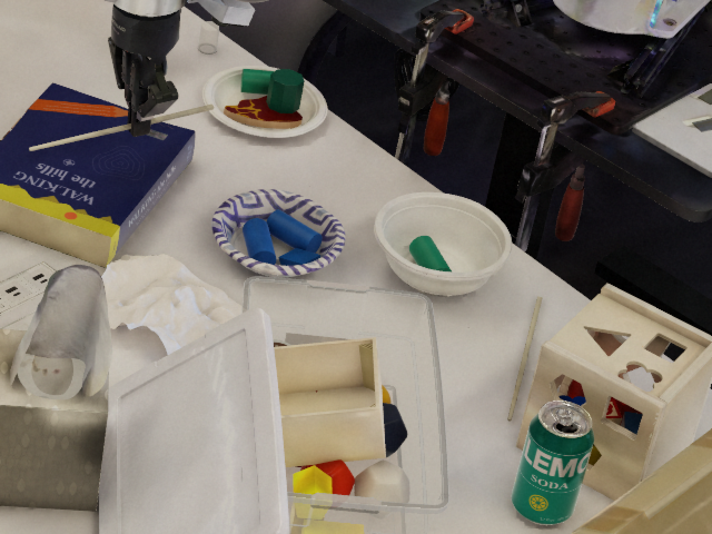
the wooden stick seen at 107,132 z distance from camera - 2.7 m
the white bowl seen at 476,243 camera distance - 2.8 m
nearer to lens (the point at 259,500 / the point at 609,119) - The point at 259,500
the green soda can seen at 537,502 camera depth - 2.4 m
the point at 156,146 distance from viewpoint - 2.8 m
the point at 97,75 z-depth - 3.0 m
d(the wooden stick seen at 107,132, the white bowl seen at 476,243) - 0.4 m
